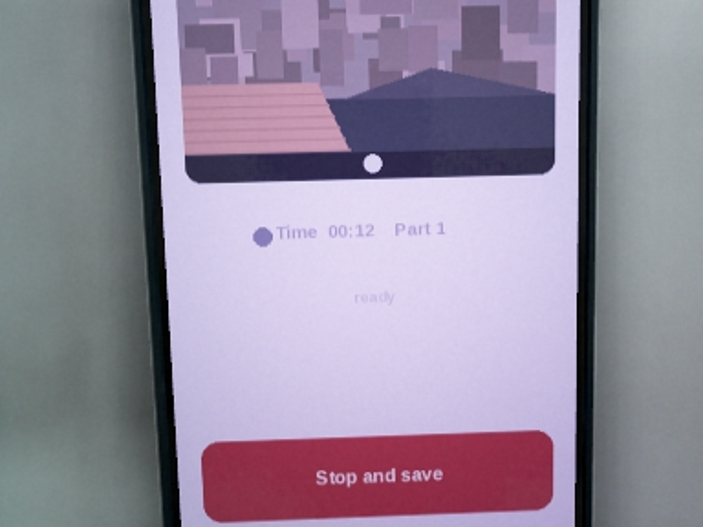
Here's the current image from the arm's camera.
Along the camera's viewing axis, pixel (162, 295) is 14 centimetres out.
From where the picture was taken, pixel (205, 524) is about 14 centimetres away.
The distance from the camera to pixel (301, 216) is 13 centimetres.
